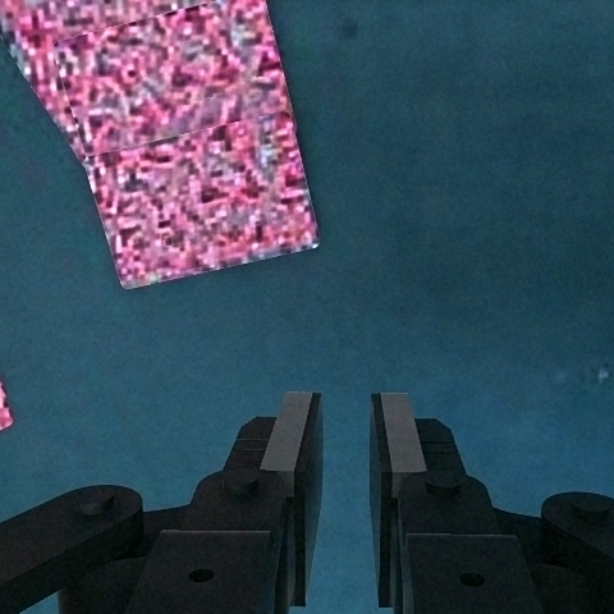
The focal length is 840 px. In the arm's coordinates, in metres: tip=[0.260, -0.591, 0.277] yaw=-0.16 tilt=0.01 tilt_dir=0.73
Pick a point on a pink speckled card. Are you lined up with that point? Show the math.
Pink speckled card: pixel (248, 182)
Where the gripper would land: (349, 255)
Offset right in the picture ≈ -0.041 m
Offset up in the picture ≈ 0.031 m
Picture right, in the arm's axes = (cos(yaw), sin(yaw)) = (cos(-0.16), sin(-0.16)) = (0.987, -0.159)
Picture up, in the arm's axes = (-sin(yaw), cos(yaw)) = (0.159, 0.987)
Move = offset right · picture right + offset up · picture up = -0.041 · (0.987, -0.159) + 0.031 · (0.159, 0.987) = (-0.036, 0.037) m
Target = tip + move = (0.260, -0.591) + (-0.036, 0.037) = (0.224, -0.554) m
Distance to move = √((-0.036)² + 0.037²) = 0.052 m
Lined up (within 0.02 m)? 0.052 ≥ 0.02, so no
